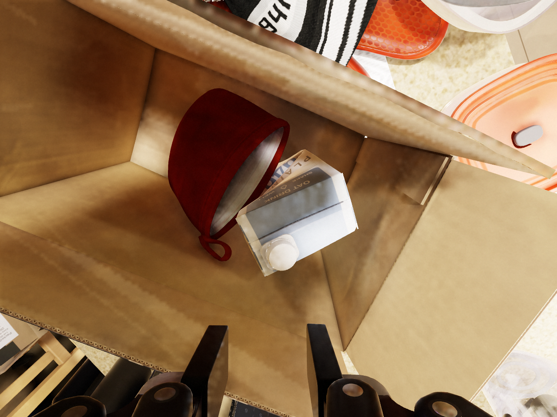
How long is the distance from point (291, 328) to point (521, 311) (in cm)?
15.2

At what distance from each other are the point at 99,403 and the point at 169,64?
41.6 centimetres

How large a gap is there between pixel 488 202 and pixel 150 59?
40.6 cm

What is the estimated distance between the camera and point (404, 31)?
1.170 ft

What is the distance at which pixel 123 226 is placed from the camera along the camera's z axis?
11.00 inches

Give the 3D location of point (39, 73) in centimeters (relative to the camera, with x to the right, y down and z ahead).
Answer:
(-18.6, -10.5, 23.6)

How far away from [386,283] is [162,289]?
16.2 centimetres

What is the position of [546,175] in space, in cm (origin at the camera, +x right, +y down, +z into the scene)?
(10.1, -1.2, 11.4)

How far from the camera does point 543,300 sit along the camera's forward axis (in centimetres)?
13.4

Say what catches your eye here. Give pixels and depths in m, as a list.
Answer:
- dark red cloth (235, 144): 0.286 m
- chair (49, 383): 0.776 m
- oat milk carton (317, 216): 0.255 m

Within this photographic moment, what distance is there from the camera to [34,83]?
0.23 m

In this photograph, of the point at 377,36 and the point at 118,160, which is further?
the point at 118,160

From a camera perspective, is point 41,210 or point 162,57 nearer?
point 41,210

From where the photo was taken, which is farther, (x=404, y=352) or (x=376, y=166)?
(x=376, y=166)

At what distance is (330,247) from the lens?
388 millimetres

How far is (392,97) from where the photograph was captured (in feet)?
0.36

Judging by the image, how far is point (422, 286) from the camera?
0.626 feet

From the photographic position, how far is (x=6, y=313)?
0.15 metres
